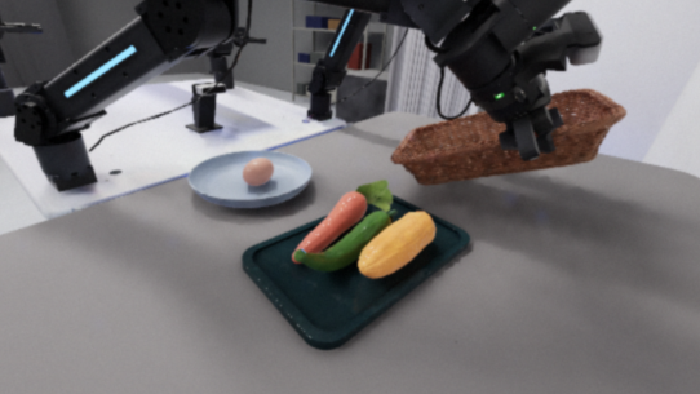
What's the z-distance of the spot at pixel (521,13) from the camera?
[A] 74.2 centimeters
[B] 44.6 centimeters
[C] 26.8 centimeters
C
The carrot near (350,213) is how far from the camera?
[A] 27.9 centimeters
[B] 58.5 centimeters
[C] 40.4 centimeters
C
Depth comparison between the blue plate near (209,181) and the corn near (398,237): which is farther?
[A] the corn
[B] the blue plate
B
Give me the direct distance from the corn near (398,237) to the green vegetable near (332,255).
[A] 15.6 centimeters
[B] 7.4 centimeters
B
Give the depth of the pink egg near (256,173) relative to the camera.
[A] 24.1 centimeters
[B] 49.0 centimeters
B
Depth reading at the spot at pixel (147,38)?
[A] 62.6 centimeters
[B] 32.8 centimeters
B
